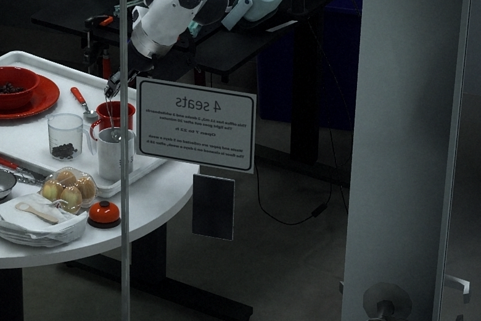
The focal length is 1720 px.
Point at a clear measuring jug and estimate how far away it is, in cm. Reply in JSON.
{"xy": [69, 128], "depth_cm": 397.5}
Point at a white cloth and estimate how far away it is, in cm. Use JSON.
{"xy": [5, 224], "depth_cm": 360.6}
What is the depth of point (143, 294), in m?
4.791
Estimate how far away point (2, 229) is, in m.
3.628
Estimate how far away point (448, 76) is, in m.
2.737
